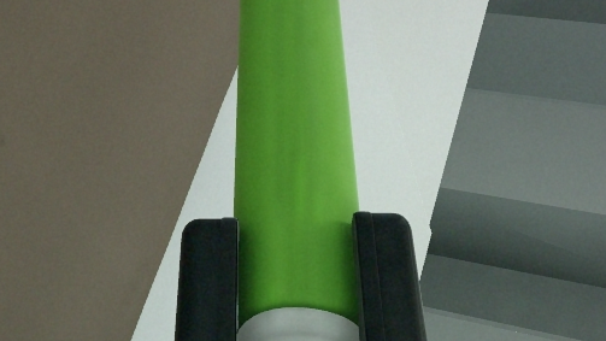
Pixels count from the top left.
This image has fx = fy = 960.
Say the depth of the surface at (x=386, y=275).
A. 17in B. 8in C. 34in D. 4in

D. 4in

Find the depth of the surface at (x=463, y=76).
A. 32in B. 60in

B. 60in

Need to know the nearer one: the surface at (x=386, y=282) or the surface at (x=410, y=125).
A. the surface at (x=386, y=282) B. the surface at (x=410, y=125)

A. the surface at (x=386, y=282)

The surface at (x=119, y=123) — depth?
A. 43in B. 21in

B. 21in

